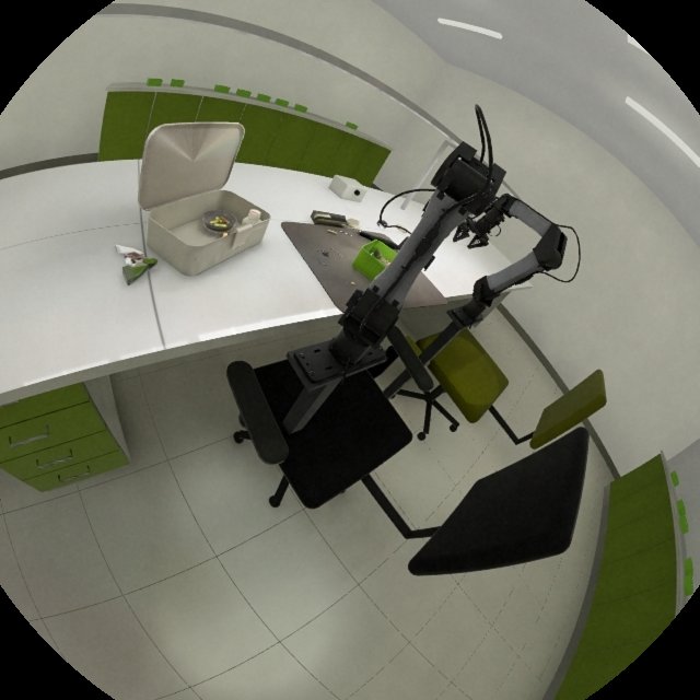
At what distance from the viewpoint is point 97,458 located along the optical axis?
601 mm

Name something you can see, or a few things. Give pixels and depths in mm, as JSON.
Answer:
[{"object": "beige storage box", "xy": [191, 186], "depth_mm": 557}, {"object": "grey bowl", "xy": [230, 218], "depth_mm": 680}]

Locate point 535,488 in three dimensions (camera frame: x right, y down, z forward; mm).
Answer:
(377, 281, 460)

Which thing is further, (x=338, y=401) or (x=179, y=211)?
(x=338, y=401)

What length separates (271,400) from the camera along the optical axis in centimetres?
81.5

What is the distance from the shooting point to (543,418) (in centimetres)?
116.6

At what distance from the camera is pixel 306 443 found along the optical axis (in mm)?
783

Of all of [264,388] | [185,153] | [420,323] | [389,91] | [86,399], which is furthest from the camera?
[420,323]

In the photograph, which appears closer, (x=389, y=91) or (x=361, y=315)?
(x=361, y=315)

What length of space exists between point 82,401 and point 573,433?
1105 mm

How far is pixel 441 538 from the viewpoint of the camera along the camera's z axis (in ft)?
1.812

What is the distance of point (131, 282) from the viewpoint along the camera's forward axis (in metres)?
0.437

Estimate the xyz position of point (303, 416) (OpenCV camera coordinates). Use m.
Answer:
(-0.113, 0.161, 0.687)

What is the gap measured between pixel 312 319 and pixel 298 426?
29.5 centimetres

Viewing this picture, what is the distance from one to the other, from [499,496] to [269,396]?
26.50 inches

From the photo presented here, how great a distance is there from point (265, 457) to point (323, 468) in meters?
0.225

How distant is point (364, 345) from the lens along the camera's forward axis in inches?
19.97

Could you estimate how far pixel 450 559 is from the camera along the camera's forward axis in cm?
44.0
